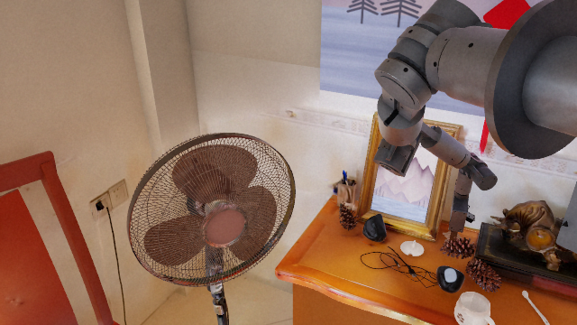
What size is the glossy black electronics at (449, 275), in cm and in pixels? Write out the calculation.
True size ≈ 7.0 cm
Opposite edges: (444, 290), (453, 268)
Apparent size = √((453 - 444)² + (290 - 268)²) = 24 px
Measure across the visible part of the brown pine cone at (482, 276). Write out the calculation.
True size ≈ 6.4 cm
Opposite edges: (476, 283), (491, 268)
Apparent size = √((491 - 476)² + (283 - 268)²) = 21 px
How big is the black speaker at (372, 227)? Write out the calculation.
True size ≈ 8.4 cm
Opposite edges: (370, 216), (376, 241)
Apparent size = √((376 - 370)² + (241 - 216)²) = 26 px
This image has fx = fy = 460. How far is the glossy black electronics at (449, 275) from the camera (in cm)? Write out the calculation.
Distance from the camera = focal length × true size / apparent size = 460 × 7.0 / 24 = 134.2 cm
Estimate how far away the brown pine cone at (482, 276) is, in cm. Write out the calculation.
Distance from the camera = focal length × true size / apparent size = 460 × 6.4 / 21 = 140.2 cm
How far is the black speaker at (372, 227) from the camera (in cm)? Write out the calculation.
Distance from the camera = focal length × true size / apparent size = 460 × 8.4 / 26 = 148.6 cm
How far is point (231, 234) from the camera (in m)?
1.198
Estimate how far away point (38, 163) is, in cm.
127.0
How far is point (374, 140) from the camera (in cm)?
159.0
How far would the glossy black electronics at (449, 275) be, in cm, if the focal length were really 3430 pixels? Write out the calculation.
Distance from the camera = focal length × true size / apparent size = 3430 × 7.0 / 24 = 1000.4 cm
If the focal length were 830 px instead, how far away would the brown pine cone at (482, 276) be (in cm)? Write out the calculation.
Distance from the camera = focal length × true size / apparent size = 830 × 6.4 / 21 = 253.0 cm
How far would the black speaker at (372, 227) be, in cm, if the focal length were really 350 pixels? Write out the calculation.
Distance from the camera = focal length × true size / apparent size = 350 × 8.4 / 26 = 113.1 cm
